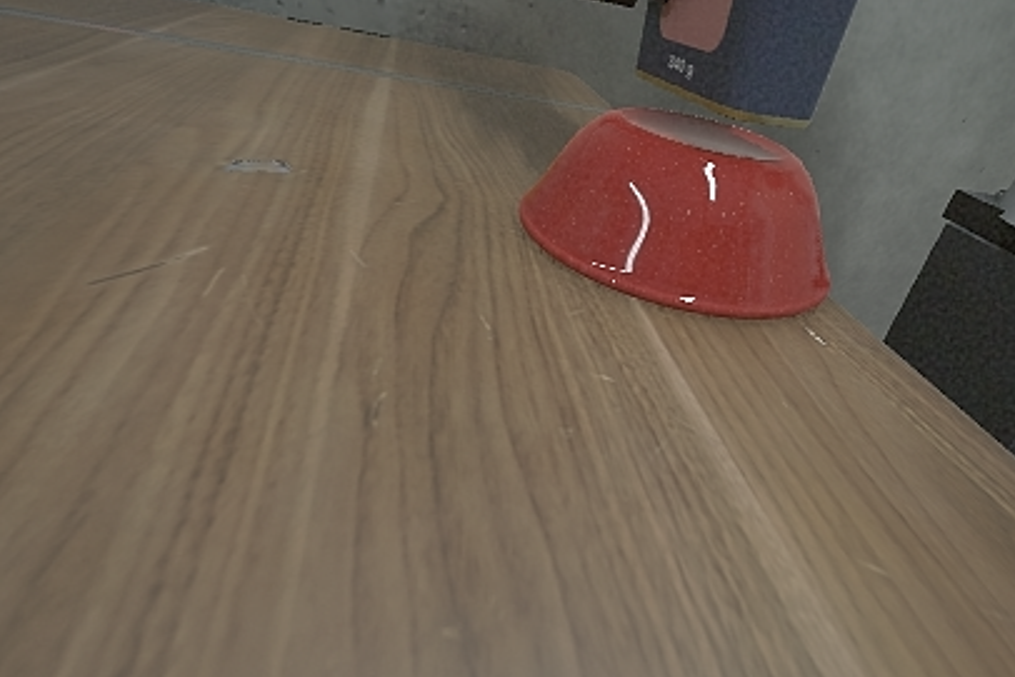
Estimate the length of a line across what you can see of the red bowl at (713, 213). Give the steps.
True span ≈ 13.1 cm
Opposite edges: (542, 176), (822, 246)
Apparent span = √((822 − 542)² + (246 − 176)²) = 289 px
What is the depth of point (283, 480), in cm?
12.8
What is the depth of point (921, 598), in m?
0.137
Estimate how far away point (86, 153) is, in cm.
24.8
